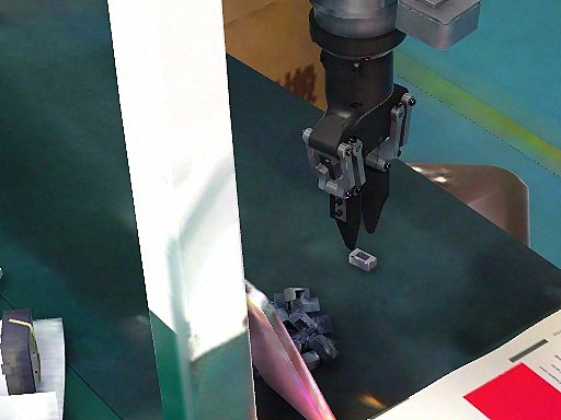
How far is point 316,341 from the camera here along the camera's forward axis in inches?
45.73

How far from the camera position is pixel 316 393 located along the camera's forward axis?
106.3 cm

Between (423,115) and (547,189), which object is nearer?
(547,189)

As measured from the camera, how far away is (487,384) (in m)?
1.146

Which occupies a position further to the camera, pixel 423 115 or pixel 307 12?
pixel 423 115

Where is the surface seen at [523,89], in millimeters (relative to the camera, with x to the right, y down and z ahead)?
(416, -207, 2779)

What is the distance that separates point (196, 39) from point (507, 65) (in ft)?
6.677

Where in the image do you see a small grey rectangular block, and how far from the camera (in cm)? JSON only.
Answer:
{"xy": [362, 260], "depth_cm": 124.8}

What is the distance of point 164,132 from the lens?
880 millimetres

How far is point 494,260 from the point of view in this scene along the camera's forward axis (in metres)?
1.254

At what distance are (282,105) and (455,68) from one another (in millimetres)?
1445

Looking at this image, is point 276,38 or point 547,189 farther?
point 547,189

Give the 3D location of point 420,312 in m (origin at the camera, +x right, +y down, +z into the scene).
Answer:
(0.104, 0.076, 1.211)

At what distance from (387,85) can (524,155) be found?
1522mm

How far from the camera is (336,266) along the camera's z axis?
1257 mm

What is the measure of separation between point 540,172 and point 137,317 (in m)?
1.474

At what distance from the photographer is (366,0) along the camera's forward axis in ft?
3.510

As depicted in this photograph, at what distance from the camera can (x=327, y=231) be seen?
1.292m
